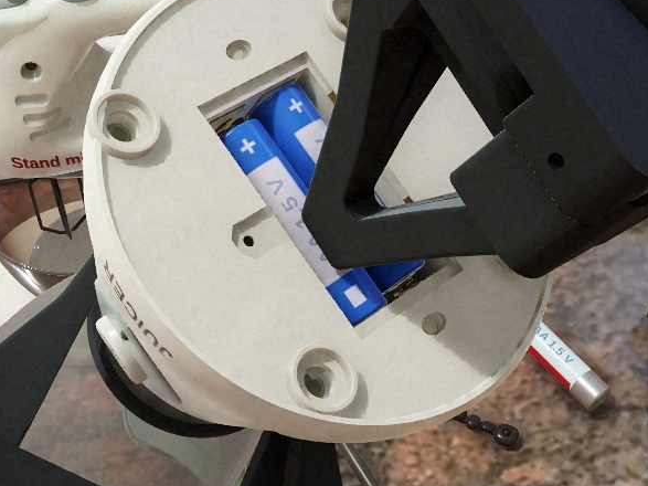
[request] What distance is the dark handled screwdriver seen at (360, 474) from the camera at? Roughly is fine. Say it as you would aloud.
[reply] Sixty centimetres.
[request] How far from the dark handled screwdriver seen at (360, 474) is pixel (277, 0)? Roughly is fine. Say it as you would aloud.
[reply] Thirty-three centimetres.
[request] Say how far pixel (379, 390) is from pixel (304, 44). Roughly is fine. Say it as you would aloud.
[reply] Eight centimetres.
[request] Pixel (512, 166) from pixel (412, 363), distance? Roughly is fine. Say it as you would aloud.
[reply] Ten centimetres.
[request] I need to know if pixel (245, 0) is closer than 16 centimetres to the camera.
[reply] No.
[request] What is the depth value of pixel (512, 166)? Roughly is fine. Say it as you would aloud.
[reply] Twenty centimetres.
